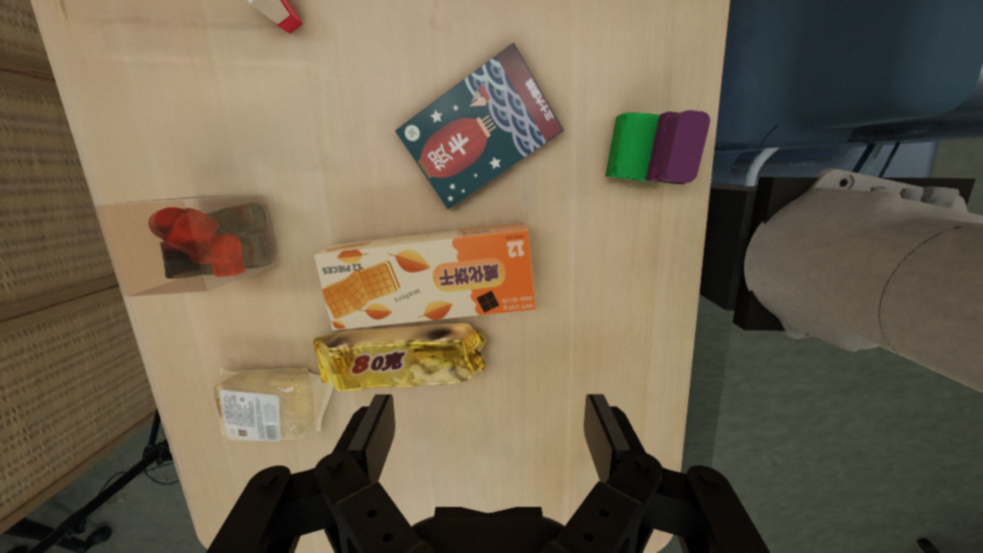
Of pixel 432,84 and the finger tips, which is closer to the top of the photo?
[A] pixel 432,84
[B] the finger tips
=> A
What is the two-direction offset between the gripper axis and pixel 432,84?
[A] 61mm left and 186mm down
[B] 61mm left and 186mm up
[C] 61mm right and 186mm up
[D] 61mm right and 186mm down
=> B
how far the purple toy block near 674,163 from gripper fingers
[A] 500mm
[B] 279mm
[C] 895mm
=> B
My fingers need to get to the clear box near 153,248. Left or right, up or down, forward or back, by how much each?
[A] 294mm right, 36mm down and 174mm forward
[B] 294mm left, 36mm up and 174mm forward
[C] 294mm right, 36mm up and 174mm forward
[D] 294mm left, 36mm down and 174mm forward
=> B
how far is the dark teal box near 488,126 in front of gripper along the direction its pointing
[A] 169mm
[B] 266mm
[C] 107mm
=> B
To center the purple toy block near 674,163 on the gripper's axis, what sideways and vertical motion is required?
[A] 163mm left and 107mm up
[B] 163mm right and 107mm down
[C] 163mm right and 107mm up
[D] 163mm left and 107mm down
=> C
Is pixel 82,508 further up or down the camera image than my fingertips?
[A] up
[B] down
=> B
